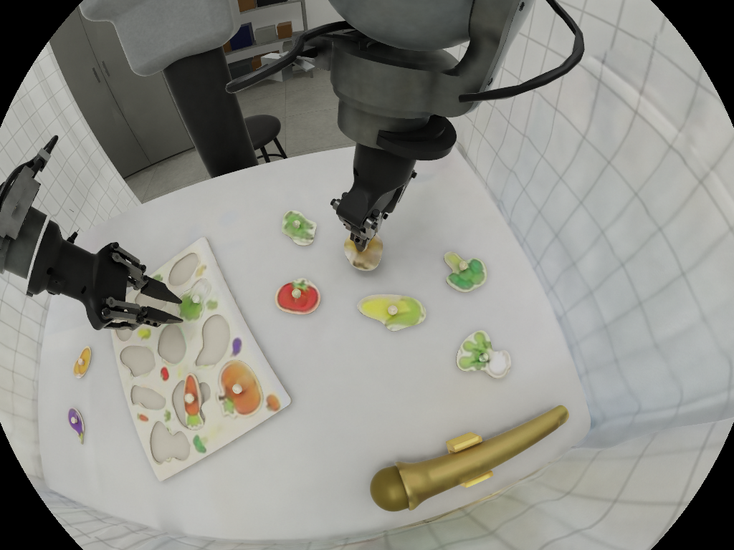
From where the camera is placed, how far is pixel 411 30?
0.08 metres

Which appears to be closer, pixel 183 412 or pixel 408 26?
pixel 408 26

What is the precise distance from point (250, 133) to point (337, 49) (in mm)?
1165

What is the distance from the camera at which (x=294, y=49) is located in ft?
0.31

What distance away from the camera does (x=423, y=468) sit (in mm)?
209

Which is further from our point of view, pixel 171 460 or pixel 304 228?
pixel 304 228

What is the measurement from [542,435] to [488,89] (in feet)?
1.06

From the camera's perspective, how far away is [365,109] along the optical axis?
0.429ft

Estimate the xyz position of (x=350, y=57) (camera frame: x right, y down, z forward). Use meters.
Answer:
(-0.008, -0.108, 0.105)

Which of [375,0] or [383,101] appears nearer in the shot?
[375,0]

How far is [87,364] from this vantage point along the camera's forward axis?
271 mm

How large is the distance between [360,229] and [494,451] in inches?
10.38

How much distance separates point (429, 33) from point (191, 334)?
393mm

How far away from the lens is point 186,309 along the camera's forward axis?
1.067ft

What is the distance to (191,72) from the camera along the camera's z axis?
318mm

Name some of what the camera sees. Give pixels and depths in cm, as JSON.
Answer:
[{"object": "wooden vegetable puzzle board", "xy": [142, 370], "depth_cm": 28.1}, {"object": "gold toy microphone", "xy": [434, 473], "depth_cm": 20.3}]

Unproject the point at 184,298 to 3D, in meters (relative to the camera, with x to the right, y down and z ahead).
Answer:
(-0.265, 0.034, 0.334)

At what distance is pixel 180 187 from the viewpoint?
5.141 feet
